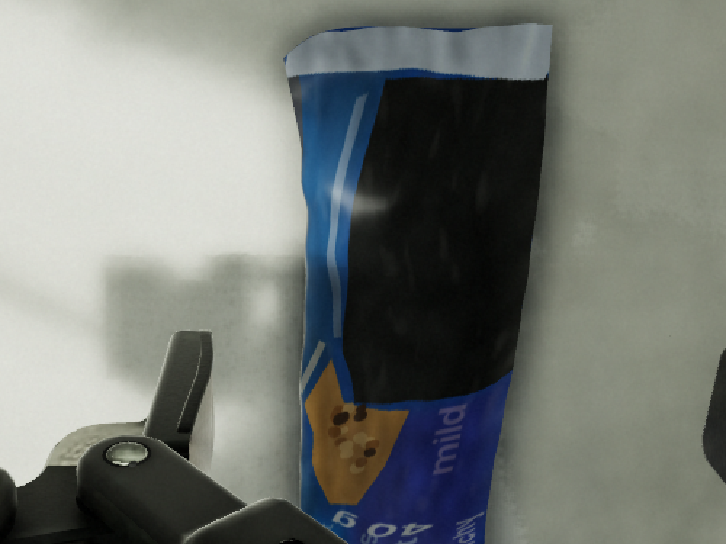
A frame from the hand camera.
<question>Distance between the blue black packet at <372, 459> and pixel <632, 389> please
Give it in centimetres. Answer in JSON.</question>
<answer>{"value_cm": 6.4}</answer>
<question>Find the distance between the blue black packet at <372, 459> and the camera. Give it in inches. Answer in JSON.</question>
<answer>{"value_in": 8.1}</answer>
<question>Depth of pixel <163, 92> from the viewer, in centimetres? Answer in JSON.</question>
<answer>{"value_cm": 18.7}</answer>
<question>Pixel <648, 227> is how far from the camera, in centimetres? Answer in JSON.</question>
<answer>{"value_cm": 20.6}</answer>
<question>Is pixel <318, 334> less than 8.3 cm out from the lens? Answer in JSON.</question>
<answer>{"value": false}</answer>
